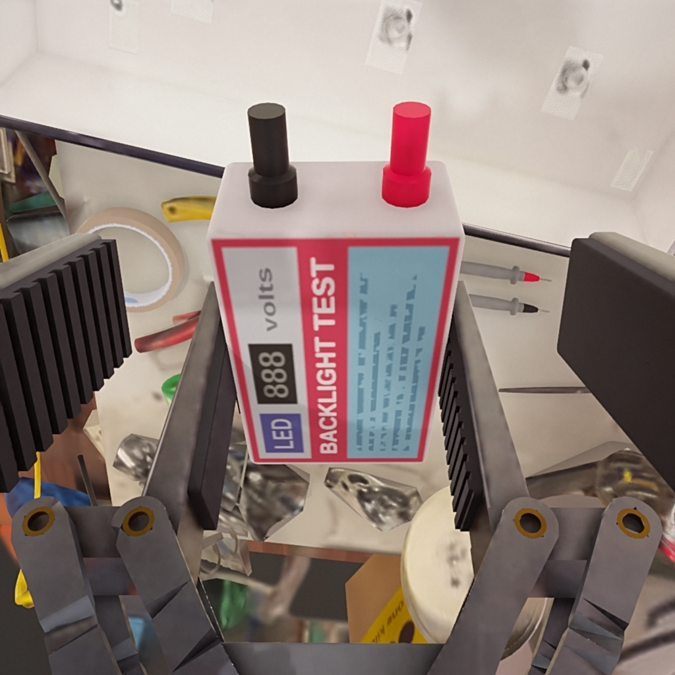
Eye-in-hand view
- The white led tester box at (356, 265) and the grey tester probe at (478, 268): how much farther off is the second one? (in inches) Number only.
= 13.8
- The spot at pixel (226, 323) and the slim dark grey rod at (579, 388): how much farther off is the second one? (in inches) Number only.
= 16.5
- The spot at pixel (494, 619) and the pliers at (170, 337): how much farther off is the second one? (in inches) Number only.
= 16.1
- The spot at pixel (168, 238) and the spot at pixel (59, 194): how much farther off is the second one? (in inches) Number only.
= 7.0
- The spot at pixel (261, 252) and the spot at pixel (439, 389): how much farther off is the second one? (in inches) Number only.
= 1.2
- What's the distance to the tan tape roll at (96, 222) from the camera position? (in inches) Number only.
= 17.8
